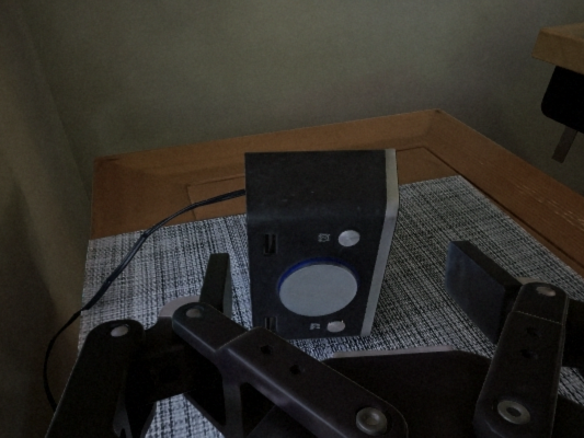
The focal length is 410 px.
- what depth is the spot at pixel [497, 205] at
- 35.9 centimetres
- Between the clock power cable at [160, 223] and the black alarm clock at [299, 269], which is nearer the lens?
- the black alarm clock
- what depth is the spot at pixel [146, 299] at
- 26.0 centimetres
